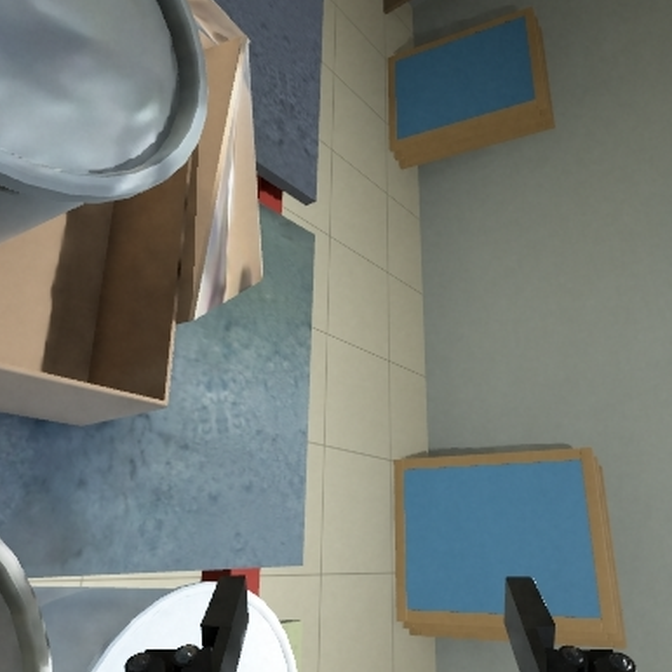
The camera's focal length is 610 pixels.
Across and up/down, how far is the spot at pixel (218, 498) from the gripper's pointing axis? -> 13.5 cm left; 17.9 cm down
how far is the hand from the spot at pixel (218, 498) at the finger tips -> 42.6 cm
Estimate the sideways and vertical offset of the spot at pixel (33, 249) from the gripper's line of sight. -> 25.3 cm left; 5.8 cm up
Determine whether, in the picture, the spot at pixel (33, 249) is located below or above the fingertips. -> above
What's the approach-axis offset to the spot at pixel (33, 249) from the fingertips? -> 31.6 cm
